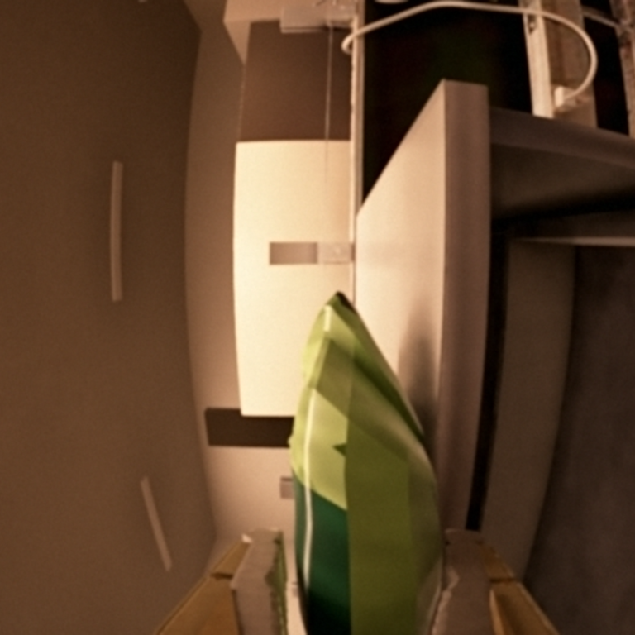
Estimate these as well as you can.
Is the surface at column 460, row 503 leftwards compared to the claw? no
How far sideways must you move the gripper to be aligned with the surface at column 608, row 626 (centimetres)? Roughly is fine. Should be 25 centimetres to the right.
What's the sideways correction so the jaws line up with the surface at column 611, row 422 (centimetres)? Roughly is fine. 24 centimetres to the right or so.
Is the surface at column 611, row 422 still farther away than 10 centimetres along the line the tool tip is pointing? yes
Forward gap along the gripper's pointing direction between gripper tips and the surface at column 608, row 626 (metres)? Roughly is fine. 0.13 metres along the approach axis.
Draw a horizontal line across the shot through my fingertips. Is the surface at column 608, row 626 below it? Yes.
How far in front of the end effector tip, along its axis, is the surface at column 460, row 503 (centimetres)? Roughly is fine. I'd say 3 centimetres.
